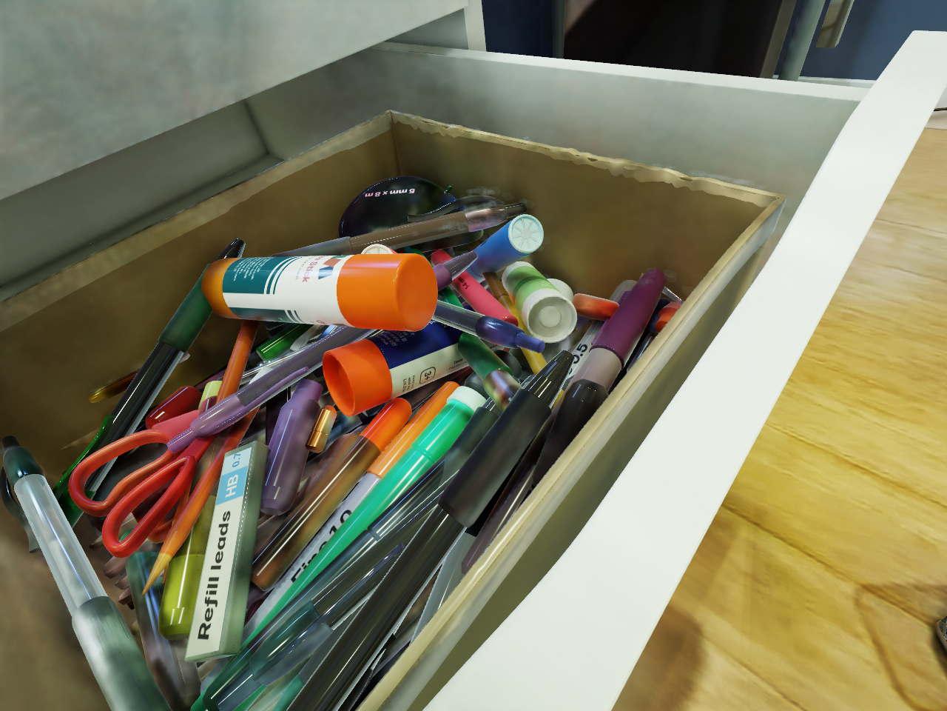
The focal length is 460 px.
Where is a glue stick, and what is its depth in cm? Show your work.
Location: (300, 293)
Edges: (278, 257), (278, 322)
Size in the image = 322 - 257 = 65 px
Real size: about 2.6 cm
Depth = focal length * real size / size in the image = 460 * 2.6 / 65 = 18.4 cm
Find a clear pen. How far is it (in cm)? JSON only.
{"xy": [71, 562], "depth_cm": 12.1}
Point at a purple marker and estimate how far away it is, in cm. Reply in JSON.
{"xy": [638, 309], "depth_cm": 17.1}
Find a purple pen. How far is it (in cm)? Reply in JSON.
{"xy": [239, 406], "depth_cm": 17.5}
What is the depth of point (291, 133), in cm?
45.2
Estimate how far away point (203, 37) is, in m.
0.175
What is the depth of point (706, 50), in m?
0.896
